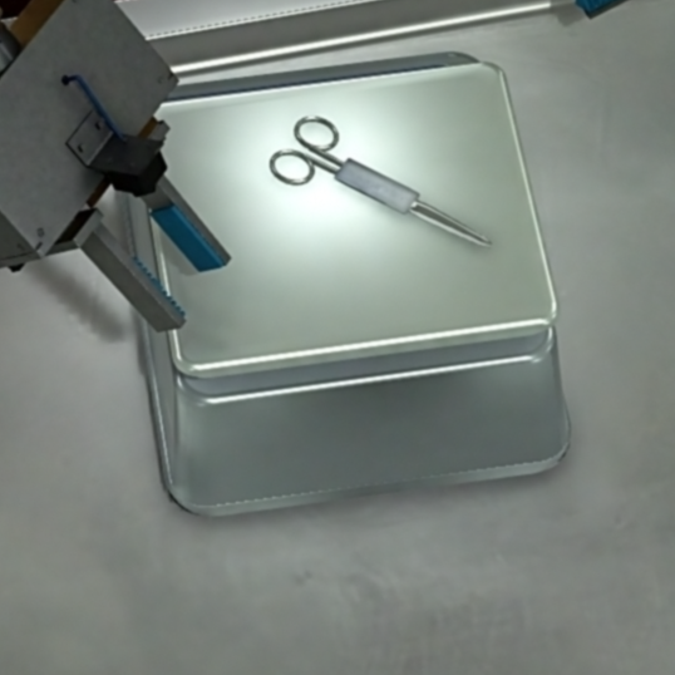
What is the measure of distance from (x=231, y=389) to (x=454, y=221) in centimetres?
16.3

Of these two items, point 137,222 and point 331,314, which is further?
point 137,222

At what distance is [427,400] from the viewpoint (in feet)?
6.237

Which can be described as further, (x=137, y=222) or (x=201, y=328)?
(x=137, y=222)

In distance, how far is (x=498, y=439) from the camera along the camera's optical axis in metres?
1.926

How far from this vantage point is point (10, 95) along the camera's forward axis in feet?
5.656

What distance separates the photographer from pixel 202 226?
71.31 inches

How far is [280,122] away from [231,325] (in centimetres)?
14.2

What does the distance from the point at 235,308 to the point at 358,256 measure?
0.259 feet

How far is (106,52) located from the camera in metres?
1.768

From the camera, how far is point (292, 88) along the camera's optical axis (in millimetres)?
1949

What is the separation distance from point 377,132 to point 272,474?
21.2cm

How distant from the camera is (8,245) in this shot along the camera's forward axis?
173.3 cm

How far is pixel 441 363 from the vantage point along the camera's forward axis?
1.892 m

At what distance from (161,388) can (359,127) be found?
0.643 ft

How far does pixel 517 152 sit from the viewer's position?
193.1 centimetres

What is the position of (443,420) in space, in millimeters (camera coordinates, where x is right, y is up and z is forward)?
(62, -49, 1912)

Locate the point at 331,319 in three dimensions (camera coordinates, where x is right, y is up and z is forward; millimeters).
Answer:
(-3, 10, 1870)

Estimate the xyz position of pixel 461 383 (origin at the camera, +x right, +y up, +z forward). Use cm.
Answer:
(7.2, -2.7, 189.7)

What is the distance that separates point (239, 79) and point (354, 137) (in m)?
0.167
